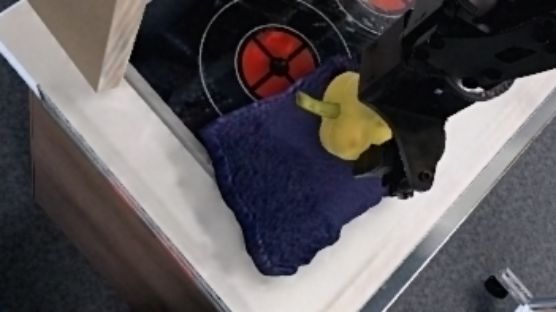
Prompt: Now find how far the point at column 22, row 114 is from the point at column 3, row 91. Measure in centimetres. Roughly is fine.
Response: 5

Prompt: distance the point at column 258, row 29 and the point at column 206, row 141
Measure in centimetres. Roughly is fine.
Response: 9

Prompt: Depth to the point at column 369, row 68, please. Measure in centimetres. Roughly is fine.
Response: 32

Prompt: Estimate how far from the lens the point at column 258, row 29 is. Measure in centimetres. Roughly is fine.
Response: 46

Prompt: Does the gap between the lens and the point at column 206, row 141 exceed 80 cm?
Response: no

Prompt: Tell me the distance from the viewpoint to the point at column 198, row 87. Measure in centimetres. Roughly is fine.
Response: 44

